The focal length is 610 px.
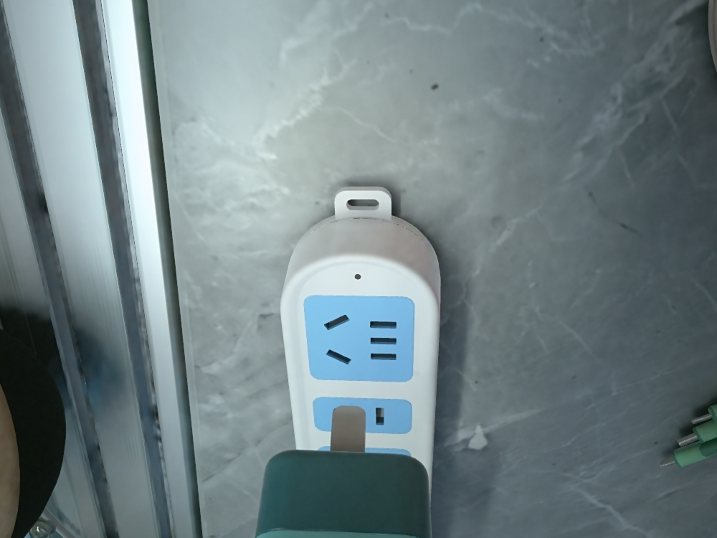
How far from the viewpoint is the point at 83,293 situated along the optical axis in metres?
0.233

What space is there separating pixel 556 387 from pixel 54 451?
188 millimetres

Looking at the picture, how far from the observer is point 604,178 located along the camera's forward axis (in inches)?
7.46

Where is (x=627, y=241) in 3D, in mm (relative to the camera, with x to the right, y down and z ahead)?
(89, -9, 200)

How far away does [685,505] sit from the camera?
26.4 cm

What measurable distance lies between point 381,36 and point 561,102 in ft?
0.184

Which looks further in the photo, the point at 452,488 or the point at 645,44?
the point at 452,488

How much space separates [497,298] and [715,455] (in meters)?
0.120

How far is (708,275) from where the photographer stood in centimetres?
20.4

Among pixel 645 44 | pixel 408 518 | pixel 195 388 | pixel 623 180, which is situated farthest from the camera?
pixel 195 388

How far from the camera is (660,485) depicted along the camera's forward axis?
259 millimetres

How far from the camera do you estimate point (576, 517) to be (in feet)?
0.897

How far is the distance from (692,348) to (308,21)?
6.87 inches

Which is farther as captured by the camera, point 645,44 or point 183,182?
point 183,182

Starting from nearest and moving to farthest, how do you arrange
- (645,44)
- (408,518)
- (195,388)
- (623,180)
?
(408,518), (645,44), (623,180), (195,388)

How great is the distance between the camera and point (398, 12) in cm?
16.9

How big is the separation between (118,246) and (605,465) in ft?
0.711

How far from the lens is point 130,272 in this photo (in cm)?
23.7

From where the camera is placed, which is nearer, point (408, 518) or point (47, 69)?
point (408, 518)

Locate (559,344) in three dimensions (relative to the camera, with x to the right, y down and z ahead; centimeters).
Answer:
(7.4, 2.8, 22.4)

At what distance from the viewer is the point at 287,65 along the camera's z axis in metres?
0.179

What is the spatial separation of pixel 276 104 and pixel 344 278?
5.8 centimetres

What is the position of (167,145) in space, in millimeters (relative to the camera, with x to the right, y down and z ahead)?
(-62, -40, 196)
